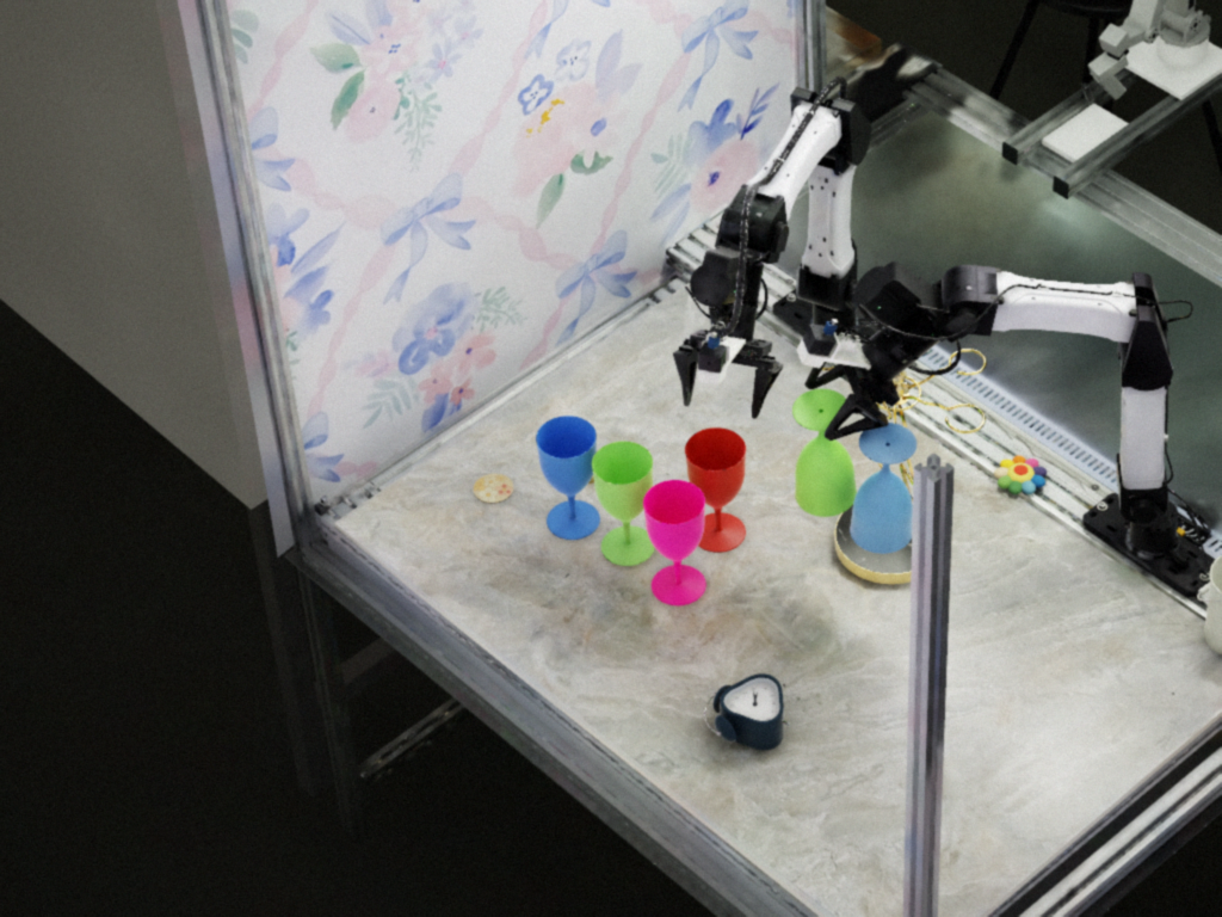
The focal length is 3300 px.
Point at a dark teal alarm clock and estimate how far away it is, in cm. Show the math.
Location: (759, 695)
Opposite edges: (739, 743), (759, 673)
Size in the image = sqrt((759 - 739)**2 + (743 - 673)**2) = 73 px
True size ~ 9.6 cm
Depth = focal length * true size / size in the image = 3300 * 9.6 / 73 = 434.0 cm
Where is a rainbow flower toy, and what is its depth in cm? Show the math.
Location: (1023, 469)
Opposite edges: (994, 474), (1046, 474)
Size in the image = 1046 - 994 = 52 px
True size ~ 7.3 cm
Depth = focal length * true size / size in the image = 3300 * 7.3 / 52 = 463.3 cm
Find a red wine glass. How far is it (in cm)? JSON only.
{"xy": [710, 456], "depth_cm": 452.3}
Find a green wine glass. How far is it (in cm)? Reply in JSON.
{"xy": [833, 484], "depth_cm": 435.7}
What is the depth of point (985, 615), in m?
4.449
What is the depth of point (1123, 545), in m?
4.505
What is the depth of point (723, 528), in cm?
457.6
